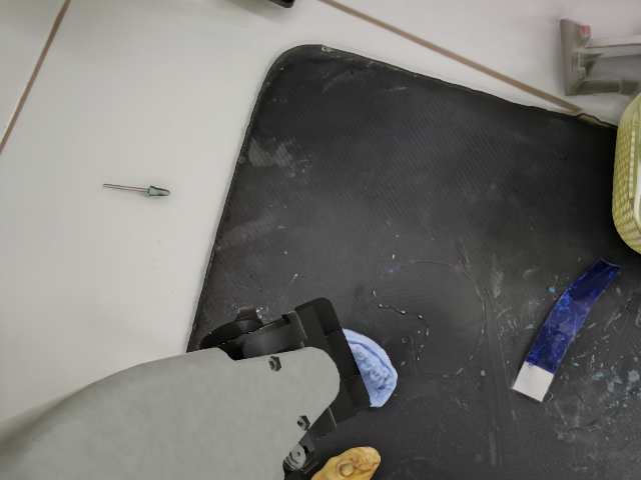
| Euclidean distance the grey tool stand located at column 630, row 45 to the blue articulating paper strip located at column 563, row 320 | 18.0 centimetres. |
| pixel column 633, row 249 to the green cone grinding bur located at column 156, row 191 dist | 30.6 centimetres. |
| true distance pixel column 315, row 141 to pixel column 396, row 180 | 5.7 centimetres. |
| camera depth of the blue articulating paper strip located at column 563, row 320 | 115.8 centimetres. |
